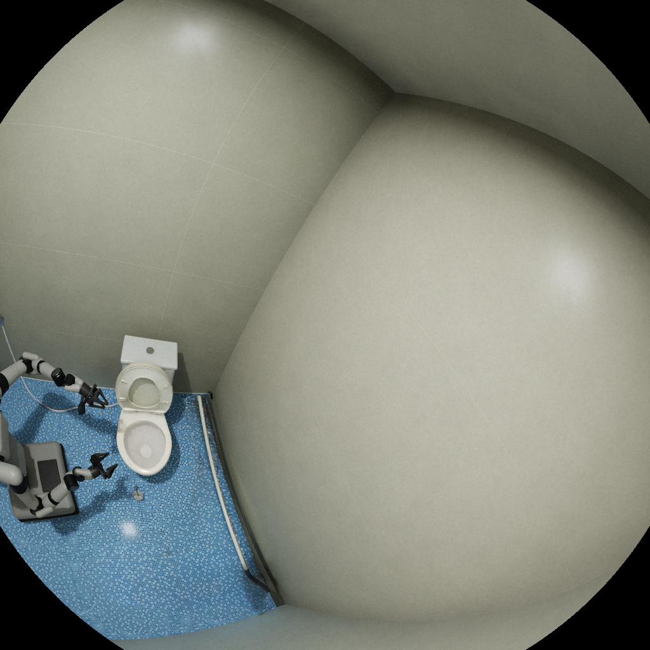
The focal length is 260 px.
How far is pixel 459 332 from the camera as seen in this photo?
0.66 meters

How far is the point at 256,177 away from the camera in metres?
1.05

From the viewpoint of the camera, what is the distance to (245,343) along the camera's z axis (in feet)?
5.60

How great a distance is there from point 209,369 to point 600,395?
2.19m

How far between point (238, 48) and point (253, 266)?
44.32 inches

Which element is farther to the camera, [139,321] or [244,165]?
[139,321]

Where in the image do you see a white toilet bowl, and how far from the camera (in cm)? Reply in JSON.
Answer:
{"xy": [143, 438], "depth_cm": 136.9}

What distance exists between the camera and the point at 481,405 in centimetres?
58.5

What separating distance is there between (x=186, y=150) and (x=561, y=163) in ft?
4.36

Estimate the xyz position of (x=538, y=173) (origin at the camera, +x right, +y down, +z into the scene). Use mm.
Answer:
(602, -427, 480)

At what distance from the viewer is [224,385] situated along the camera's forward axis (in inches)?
77.21

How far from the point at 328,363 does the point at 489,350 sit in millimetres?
633

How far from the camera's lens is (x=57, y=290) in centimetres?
89.4

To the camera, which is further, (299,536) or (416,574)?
(299,536)

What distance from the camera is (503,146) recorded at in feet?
1.82

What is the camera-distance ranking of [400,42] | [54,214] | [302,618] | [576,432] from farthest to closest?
[302,618]
[54,214]
[400,42]
[576,432]

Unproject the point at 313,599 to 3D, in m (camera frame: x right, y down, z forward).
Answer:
(-0.062, 1.535, 0.895)

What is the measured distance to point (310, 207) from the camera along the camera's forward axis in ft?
4.21
